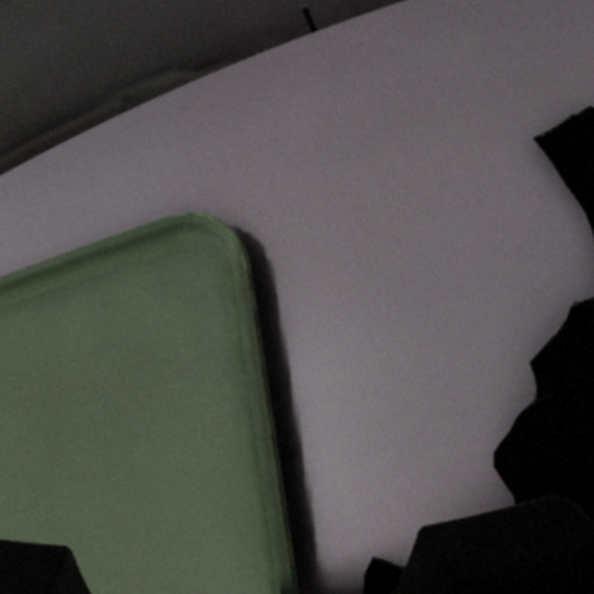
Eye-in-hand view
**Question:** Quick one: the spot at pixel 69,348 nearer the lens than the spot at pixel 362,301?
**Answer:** no

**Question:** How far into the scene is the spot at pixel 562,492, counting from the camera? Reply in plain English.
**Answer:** The distance from the camera to the spot at pixel 562,492 is 0.161 meters.

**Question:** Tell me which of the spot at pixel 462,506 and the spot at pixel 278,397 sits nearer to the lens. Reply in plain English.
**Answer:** When the spot at pixel 462,506 and the spot at pixel 278,397 are compared by distance to the camera, the closer is the spot at pixel 462,506.

